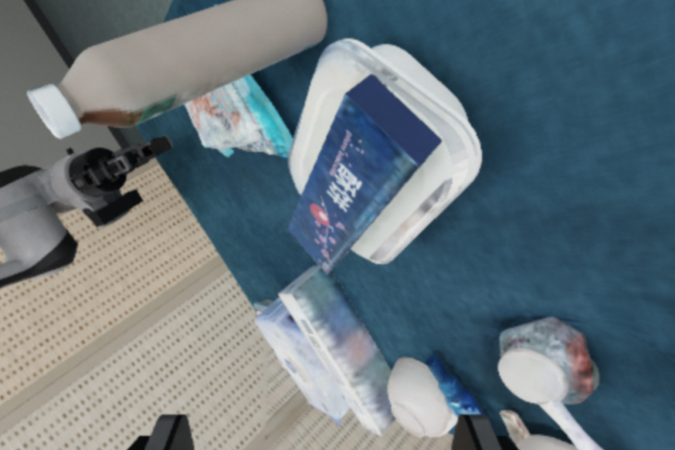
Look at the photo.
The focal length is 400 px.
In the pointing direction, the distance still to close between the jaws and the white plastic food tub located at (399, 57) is 23 cm.
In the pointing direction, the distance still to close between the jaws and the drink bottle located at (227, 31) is 24 cm.
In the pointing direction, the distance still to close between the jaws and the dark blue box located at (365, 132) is 15 cm.
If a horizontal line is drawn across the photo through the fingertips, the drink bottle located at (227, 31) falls above it.
